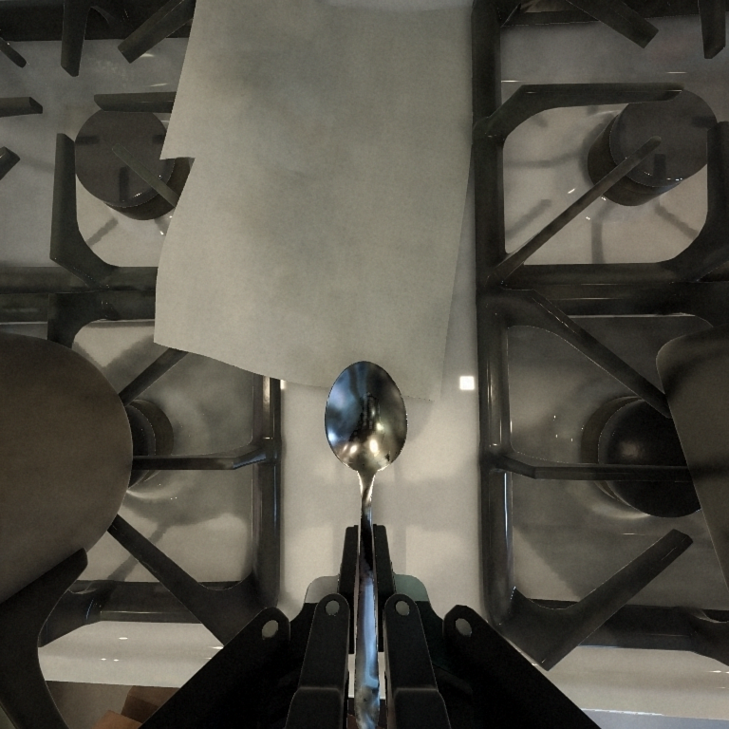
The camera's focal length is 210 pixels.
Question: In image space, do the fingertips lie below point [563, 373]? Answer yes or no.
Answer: Yes

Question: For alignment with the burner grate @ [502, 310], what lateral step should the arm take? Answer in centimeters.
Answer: 9.2 centimeters right

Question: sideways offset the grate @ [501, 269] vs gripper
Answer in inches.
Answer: 3.5 inches right

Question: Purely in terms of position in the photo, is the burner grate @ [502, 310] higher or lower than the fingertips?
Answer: Higher

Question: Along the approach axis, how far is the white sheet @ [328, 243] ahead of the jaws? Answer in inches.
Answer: ~1.1 inches

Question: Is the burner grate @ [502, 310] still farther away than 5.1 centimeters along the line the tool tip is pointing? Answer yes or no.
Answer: No

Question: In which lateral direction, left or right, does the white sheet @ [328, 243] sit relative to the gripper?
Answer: Left

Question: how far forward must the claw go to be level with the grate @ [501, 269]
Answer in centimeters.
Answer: ~1.8 centimeters

